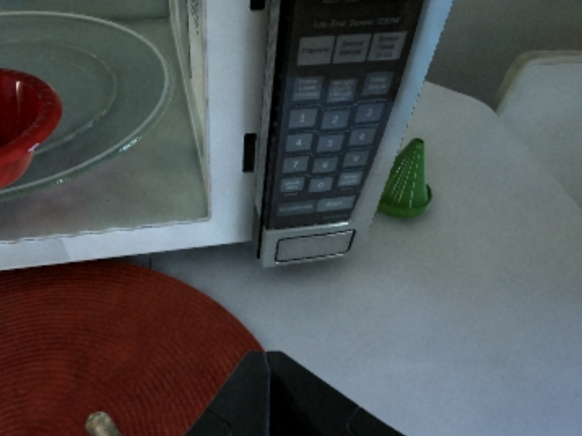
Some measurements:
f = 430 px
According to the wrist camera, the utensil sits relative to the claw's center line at 13 cm down.
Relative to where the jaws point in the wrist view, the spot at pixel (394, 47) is 10 cm up.
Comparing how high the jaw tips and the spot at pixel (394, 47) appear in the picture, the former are lower.
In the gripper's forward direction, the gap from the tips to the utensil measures 16 cm.
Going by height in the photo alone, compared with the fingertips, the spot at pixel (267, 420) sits lower.
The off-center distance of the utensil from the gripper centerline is 9 cm left.
